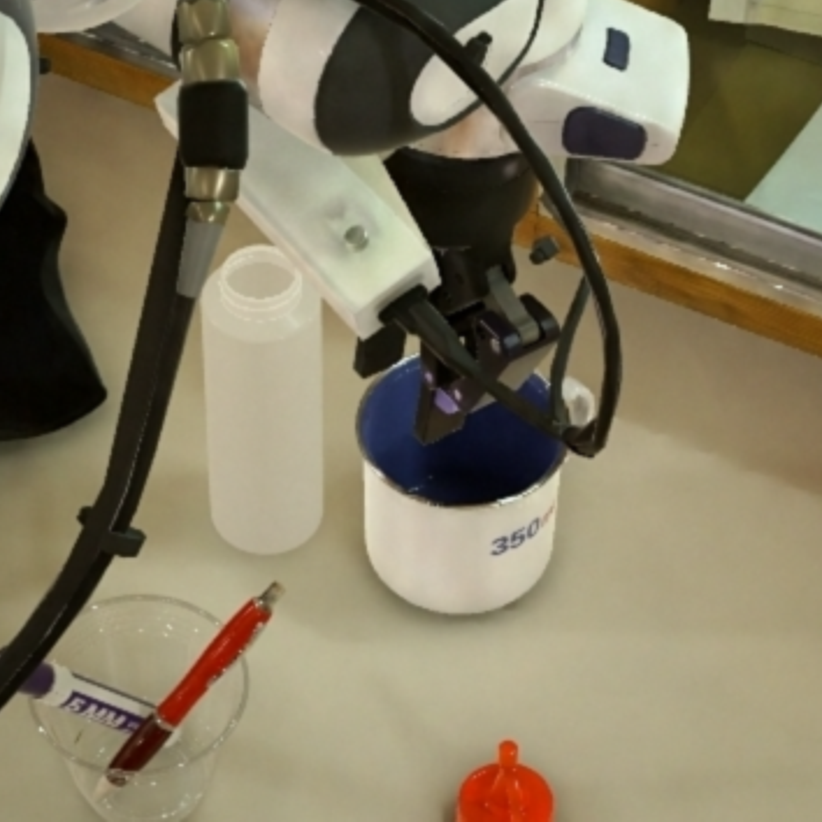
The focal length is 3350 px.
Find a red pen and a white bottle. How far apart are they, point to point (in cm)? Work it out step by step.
Red pen: at (161, 725), depth ~ 144.4 cm
White bottle: at (244, 467), depth ~ 152.2 cm
Gap in the image plane ~ 11.3 cm
Depth gap = 152.2 - 144.4 = 7.8 cm
Distance = sqrt(gap in the image plane**2 + depth gap**2) = sqrt(11.3**2 + 7.8**2) = 13.7 cm
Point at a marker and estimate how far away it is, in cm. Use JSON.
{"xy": [126, 716], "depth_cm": 145.3}
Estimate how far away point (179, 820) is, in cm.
147.1
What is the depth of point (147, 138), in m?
1.759
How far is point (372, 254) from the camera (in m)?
1.218
